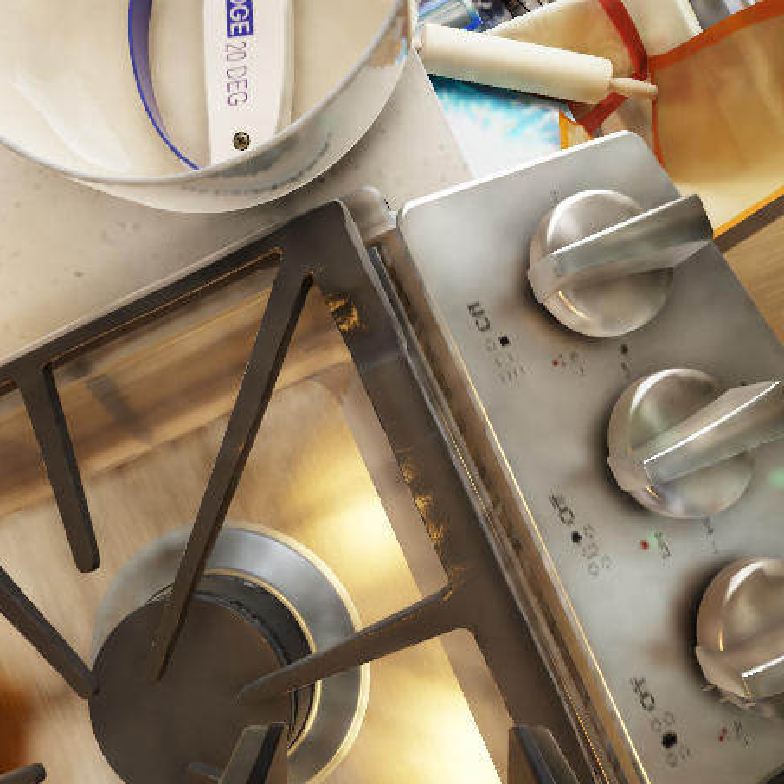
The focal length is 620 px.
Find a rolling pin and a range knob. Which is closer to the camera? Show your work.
Rolling pin: pixel (571, 68), depth ≈ 85.3 cm
Range knob: pixel (693, 454), depth ≈ 18.8 cm
Compare the depths: 18.8 < 85.3
Answer: range knob
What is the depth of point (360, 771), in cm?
28.4
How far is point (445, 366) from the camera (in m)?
0.240
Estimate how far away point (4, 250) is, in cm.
27.6
